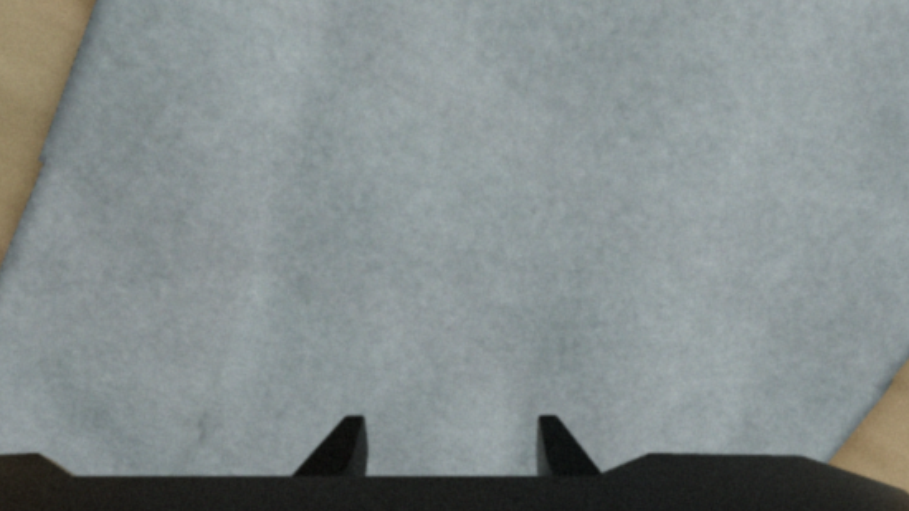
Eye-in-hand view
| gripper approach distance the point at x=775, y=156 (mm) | 107 |
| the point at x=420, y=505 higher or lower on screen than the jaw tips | lower |
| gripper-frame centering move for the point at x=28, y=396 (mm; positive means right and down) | (-149, 57) |
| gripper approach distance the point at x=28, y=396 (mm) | 81 |
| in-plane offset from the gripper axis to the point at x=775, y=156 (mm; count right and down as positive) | (101, -20) |
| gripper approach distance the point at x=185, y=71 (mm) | 110 |
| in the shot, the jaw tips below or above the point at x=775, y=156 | below |
